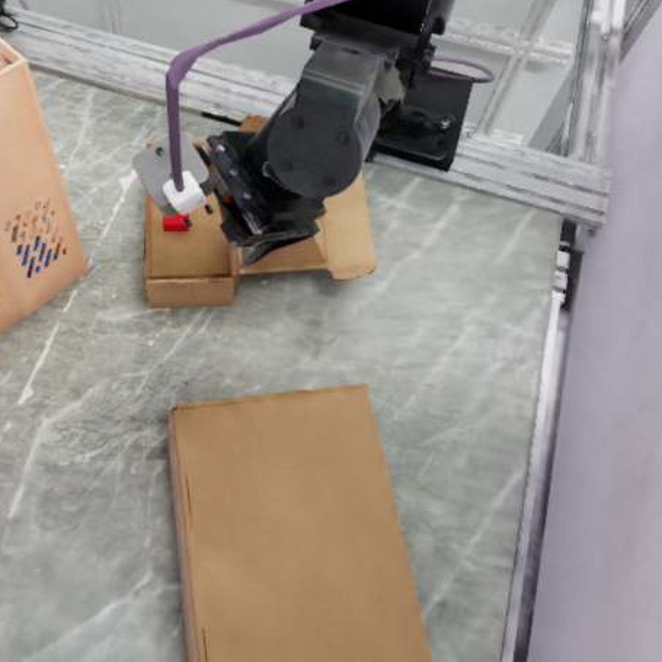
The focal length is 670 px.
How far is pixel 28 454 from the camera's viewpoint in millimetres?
608

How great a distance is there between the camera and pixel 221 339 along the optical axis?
0.703 meters

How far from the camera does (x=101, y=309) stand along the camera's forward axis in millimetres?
697

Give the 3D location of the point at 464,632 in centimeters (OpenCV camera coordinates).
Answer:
(12.0, 27.1, 59.9)

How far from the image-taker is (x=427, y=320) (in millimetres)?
755

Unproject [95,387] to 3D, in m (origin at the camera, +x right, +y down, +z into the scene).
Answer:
(-0.240, 0.057, 0.653)

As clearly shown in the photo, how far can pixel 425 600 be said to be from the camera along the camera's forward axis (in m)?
0.607

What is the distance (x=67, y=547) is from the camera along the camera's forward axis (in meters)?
0.573

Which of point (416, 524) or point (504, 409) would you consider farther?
point (504, 409)

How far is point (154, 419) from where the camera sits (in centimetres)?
64.7

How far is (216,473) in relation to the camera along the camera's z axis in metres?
0.570

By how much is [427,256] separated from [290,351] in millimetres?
205

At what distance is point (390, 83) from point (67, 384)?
0.421 meters

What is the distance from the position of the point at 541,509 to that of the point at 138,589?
0.425 meters

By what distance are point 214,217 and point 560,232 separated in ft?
1.350

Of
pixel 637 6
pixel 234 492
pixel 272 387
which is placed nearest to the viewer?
pixel 234 492

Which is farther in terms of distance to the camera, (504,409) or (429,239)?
(429,239)
